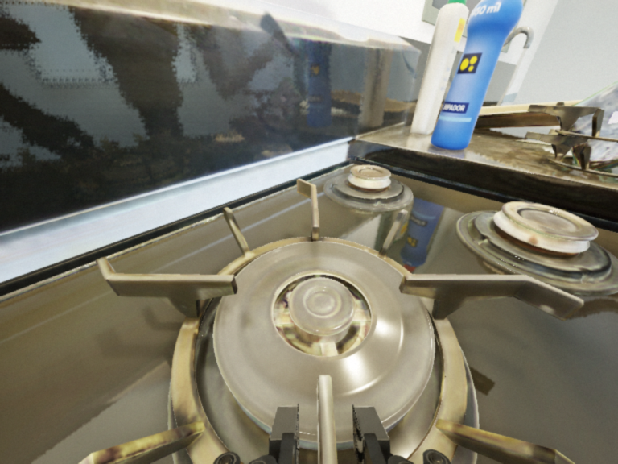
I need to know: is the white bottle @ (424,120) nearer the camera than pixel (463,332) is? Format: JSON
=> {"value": false}
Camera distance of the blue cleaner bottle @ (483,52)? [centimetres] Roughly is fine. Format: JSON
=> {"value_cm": 35}
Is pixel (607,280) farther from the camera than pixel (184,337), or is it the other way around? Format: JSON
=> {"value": "pixel (607,280)"}
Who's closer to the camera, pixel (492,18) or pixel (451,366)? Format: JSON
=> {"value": "pixel (451,366)"}
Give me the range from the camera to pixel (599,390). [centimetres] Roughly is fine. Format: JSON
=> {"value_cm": 14}
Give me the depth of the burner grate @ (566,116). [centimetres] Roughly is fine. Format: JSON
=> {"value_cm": 33}
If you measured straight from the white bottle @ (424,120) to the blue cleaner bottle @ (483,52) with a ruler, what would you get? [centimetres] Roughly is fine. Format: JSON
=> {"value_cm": 18}
